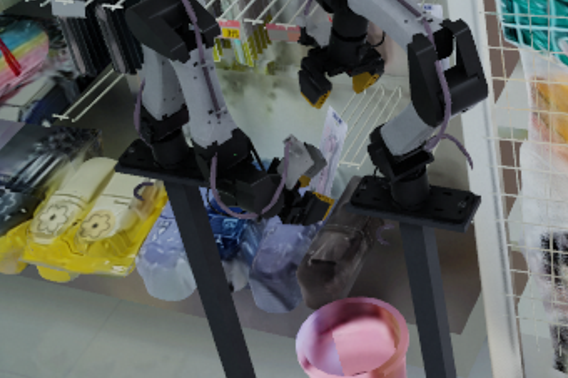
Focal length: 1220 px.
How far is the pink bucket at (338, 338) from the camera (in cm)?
240.4
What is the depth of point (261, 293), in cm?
250.6
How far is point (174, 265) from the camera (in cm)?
254.7
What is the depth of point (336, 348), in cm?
249.2
